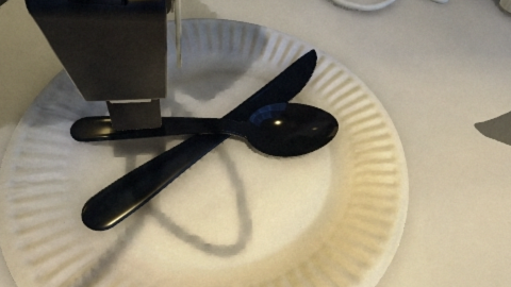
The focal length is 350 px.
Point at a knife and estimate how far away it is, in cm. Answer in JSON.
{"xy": [110, 206], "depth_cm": 17.9}
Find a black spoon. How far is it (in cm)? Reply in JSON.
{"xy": [280, 139], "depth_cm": 22.4}
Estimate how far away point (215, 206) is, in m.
0.19
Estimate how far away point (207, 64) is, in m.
0.25
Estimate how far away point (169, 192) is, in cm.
19.5
